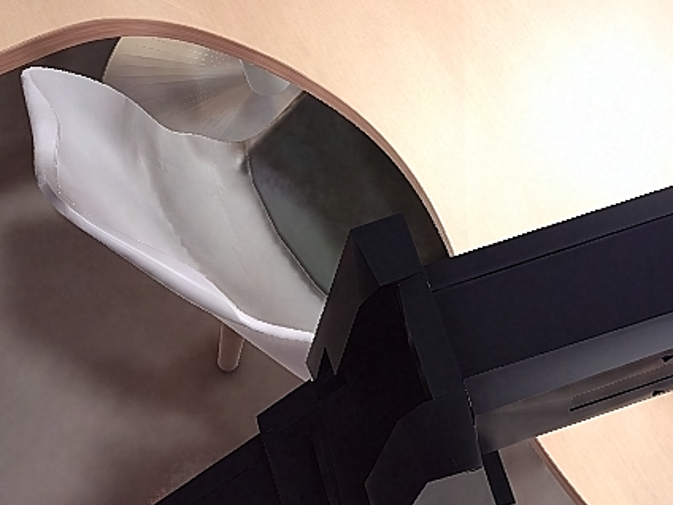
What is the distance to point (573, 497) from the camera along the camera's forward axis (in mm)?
647

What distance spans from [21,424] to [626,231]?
137.9cm

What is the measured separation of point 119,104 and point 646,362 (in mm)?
685

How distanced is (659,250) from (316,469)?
6.23 inches

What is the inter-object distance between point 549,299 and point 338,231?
0.766m

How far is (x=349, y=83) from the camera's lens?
2.630ft

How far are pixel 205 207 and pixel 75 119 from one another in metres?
0.290

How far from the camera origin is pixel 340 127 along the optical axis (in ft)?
3.729

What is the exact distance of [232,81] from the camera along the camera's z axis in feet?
5.763

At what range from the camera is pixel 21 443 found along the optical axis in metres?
1.539

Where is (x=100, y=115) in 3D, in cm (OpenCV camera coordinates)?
(-19.8, -11.6, 86.7)

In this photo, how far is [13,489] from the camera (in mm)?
1509

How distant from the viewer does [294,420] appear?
0.386 m

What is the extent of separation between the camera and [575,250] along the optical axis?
0.317 m

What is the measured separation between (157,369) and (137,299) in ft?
0.411

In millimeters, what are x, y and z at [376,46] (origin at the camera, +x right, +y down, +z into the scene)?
(32, -165, 814)

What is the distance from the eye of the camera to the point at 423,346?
0.999 feet

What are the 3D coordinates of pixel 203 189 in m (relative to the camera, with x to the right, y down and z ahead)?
(-0.142, -0.068, 1.112)
